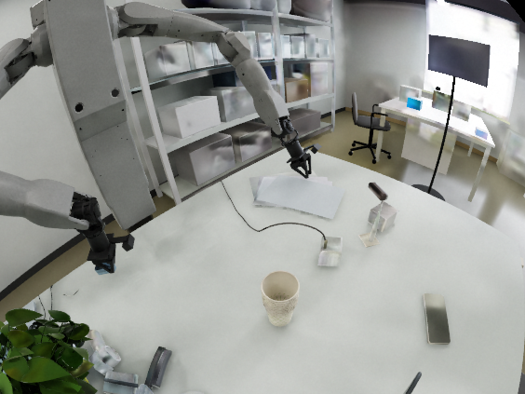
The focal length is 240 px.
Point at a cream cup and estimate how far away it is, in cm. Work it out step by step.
Position in the image: (282, 299)
Edge pixels: (262, 298), (297, 298)
Apparent size = 297 - 262 = 35 px
True size ≈ 6.8 cm
Depth = focal length * true size / apparent size = 240 * 6.8 / 35 = 46.6 cm
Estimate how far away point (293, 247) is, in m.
0.70
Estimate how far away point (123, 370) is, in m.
0.45
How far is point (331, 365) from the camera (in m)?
0.42
